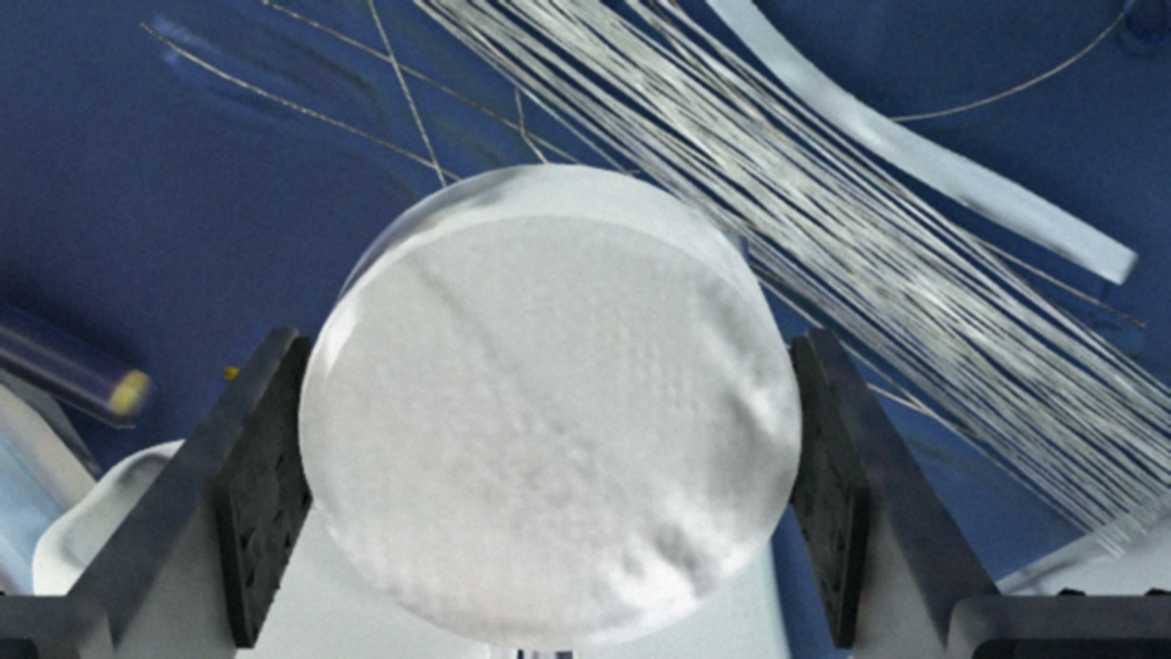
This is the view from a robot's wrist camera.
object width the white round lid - 6.9 centimetres
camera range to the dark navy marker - 32.3 centimetres
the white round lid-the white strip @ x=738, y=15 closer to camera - the white round lid
